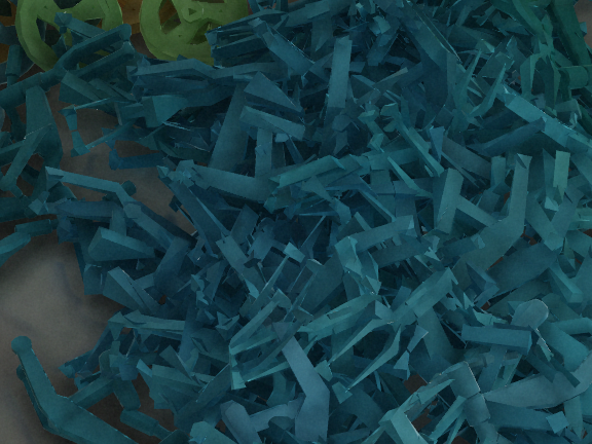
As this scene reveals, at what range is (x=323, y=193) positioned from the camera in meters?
0.627

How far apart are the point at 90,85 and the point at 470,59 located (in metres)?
0.100

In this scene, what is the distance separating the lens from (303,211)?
63.5 centimetres

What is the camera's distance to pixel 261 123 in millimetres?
652

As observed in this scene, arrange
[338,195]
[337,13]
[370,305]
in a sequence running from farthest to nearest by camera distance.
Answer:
[337,13], [338,195], [370,305]

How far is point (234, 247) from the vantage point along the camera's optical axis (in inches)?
24.75

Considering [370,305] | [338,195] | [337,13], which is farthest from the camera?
[337,13]

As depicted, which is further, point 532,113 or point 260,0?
point 260,0

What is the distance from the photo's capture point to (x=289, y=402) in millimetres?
598

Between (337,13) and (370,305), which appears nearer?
(370,305)

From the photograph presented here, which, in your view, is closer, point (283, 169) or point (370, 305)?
point (370, 305)

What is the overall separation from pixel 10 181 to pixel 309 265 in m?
0.108

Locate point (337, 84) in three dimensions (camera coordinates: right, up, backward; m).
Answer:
(0.010, 0.034, -0.651)

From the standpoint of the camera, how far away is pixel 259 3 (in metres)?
0.718

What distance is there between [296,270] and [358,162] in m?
0.030

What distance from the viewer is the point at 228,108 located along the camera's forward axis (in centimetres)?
67.2

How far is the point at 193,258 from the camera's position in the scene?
64.1cm

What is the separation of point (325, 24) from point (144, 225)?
0.082 metres

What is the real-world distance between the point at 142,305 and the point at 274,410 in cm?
5.7

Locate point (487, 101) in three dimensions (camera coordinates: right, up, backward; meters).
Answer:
(0.048, 0.030, -0.656)

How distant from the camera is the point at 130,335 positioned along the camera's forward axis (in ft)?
2.083

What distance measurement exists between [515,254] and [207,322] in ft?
0.276

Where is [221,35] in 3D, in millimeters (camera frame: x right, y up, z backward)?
(-20, 50, -702)
